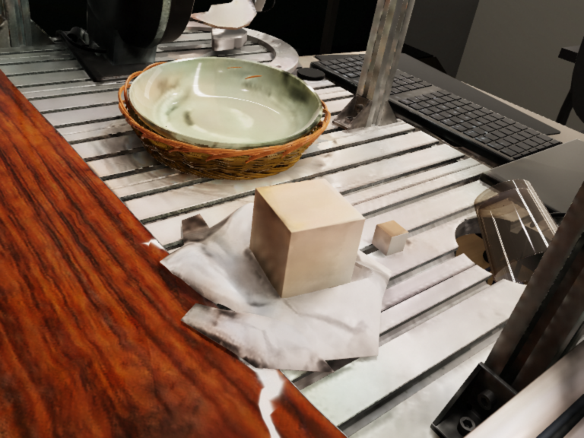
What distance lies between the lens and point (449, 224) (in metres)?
0.515

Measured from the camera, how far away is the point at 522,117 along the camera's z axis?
2.716 ft

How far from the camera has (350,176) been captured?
0.571m

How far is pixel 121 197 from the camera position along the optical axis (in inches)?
18.94

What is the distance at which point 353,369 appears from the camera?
350mm

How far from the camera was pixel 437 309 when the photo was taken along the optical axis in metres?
0.428

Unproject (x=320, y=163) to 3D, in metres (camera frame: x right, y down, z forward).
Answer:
(0.031, -0.059, 0.584)

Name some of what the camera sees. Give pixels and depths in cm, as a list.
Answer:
- crumpled white sheet (344, 333): 36.8 cm
- wicker basket (287, 153): 51.4 cm
- large block (301, 223): 37.0 cm
- small cube (393, 242): 45.3 cm

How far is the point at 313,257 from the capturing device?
383mm

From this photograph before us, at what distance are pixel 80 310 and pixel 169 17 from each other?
0.442 meters

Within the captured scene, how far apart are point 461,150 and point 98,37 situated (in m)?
0.516

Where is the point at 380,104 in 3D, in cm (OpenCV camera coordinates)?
(11.0, -14.2, 67.5)

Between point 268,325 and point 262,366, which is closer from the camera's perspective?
point 262,366

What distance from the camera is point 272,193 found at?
399 millimetres

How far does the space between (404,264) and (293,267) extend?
4.69 inches

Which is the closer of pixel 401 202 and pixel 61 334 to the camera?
pixel 61 334

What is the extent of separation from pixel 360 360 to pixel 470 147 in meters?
0.422

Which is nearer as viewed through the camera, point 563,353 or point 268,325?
point 563,353
